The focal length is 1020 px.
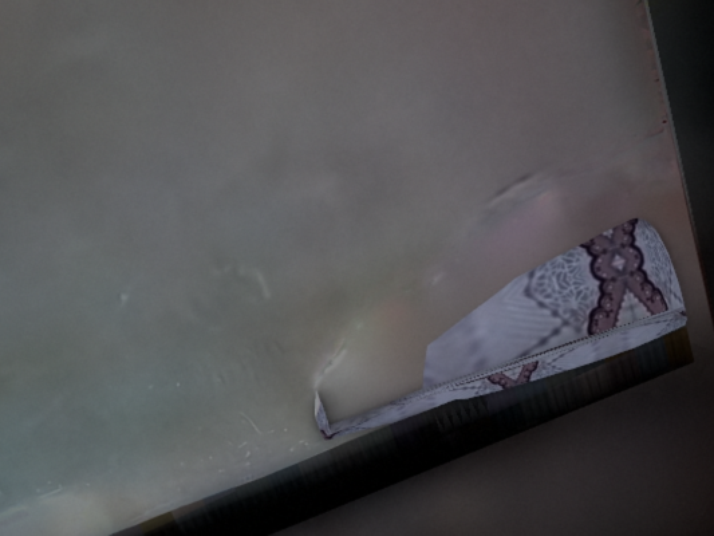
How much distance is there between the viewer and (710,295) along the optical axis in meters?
1.763

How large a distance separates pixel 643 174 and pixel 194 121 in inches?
28.84

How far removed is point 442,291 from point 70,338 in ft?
1.944

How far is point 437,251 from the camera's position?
164.2 centimetres

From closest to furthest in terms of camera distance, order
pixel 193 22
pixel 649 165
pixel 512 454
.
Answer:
pixel 193 22
pixel 649 165
pixel 512 454

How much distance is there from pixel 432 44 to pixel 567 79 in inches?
8.99

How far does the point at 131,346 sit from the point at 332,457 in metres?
0.384

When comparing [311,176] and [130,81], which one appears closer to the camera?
[130,81]

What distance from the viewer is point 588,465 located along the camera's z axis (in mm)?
1825

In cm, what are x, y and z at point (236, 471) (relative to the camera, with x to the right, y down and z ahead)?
(-19.9, 33.5, 168.6)

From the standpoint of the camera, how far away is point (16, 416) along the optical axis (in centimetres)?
158.2

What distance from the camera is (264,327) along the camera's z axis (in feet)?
5.316

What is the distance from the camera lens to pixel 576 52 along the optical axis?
1592 mm

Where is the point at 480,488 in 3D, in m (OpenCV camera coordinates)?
(0.216, 0.386, 1.792)

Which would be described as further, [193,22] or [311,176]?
[311,176]

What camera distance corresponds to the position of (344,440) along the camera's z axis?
1.709 metres

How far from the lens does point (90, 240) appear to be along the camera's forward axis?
1.523 meters
